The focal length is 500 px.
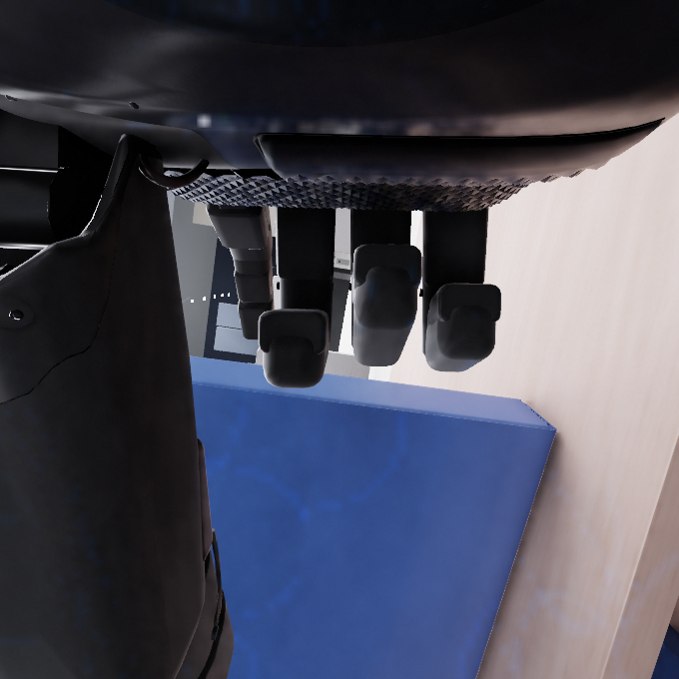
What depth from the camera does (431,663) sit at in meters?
0.29

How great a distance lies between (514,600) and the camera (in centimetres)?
27.3

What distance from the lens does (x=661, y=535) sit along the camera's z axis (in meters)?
0.19

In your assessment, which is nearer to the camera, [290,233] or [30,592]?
[30,592]

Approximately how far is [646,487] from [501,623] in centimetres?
13.7

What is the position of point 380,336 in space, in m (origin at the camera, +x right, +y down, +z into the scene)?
(0.009, -0.001, 0.106)

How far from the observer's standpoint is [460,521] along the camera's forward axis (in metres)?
0.27

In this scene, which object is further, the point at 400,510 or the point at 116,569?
the point at 400,510

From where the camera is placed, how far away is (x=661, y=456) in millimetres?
191

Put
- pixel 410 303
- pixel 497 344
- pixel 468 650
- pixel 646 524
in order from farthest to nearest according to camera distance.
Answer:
pixel 497 344
pixel 468 650
pixel 646 524
pixel 410 303

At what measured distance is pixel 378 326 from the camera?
10.0 centimetres

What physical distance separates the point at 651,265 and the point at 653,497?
0.308ft

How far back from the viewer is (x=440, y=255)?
0.13 metres

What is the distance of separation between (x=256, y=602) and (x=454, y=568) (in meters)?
0.11

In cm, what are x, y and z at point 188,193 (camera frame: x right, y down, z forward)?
(-3.3, -3.2, 11.0)

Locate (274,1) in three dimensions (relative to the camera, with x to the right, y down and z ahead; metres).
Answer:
(-0.004, -0.020, 0.029)

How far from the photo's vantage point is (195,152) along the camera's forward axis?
0.06 m

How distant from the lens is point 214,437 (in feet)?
0.78

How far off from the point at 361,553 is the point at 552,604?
0.311ft

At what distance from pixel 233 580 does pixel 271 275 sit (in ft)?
0.56

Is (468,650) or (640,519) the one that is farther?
(468,650)

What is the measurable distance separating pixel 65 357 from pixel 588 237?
0.26 metres

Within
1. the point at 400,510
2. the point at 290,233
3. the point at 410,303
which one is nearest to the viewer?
the point at 410,303
